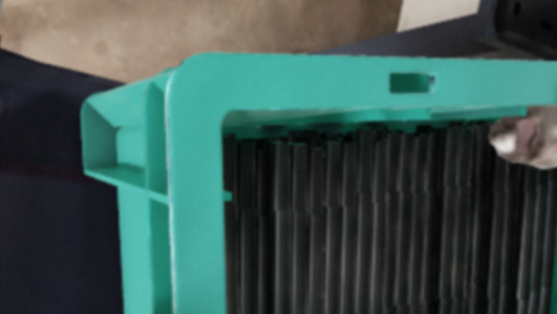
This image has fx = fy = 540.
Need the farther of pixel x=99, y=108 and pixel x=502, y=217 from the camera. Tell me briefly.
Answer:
Looks like pixel x=502, y=217.
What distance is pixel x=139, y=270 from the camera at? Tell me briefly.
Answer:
Maybe 26.2 cm.
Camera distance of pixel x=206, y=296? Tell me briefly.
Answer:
16.5 cm.
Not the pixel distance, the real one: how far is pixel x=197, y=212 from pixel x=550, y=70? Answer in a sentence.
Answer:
I'd say 16.3 cm.
